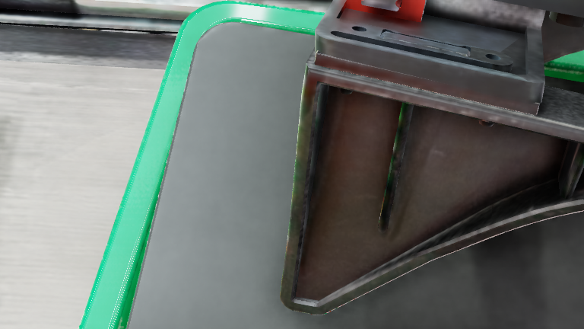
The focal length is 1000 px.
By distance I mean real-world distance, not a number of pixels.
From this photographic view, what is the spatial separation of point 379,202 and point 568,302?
0.077m

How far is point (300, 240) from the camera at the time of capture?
0.837ft

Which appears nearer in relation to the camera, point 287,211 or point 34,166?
point 287,211

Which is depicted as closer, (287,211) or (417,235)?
(417,235)

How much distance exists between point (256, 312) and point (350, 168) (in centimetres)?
6.3

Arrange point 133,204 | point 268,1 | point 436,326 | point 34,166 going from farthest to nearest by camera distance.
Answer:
point 268,1, point 34,166, point 133,204, point 436,326

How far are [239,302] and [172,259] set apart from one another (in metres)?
0.024

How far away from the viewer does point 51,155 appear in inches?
16.45

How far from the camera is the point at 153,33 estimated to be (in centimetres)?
46.5

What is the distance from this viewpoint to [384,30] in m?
0.223

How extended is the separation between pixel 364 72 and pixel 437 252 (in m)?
0.056

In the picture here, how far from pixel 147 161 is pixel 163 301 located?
0.058 m

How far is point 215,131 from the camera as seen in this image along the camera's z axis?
30.6 cm

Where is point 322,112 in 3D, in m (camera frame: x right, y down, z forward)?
(0.007, -0.012, 0.234)

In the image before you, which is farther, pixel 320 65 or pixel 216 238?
pixel 216 238

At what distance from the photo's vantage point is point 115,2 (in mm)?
452

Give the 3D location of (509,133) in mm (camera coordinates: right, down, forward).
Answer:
(51, -7, 234)

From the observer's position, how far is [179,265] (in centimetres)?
29.2

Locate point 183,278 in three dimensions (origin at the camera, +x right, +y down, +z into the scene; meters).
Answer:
(-0.032, 0.033, 0.291)

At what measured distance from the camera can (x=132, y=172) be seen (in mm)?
326

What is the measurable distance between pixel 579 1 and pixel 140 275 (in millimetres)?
144

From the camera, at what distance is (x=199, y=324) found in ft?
0.939

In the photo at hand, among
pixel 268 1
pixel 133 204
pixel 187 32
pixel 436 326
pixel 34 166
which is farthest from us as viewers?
pixel 268 1
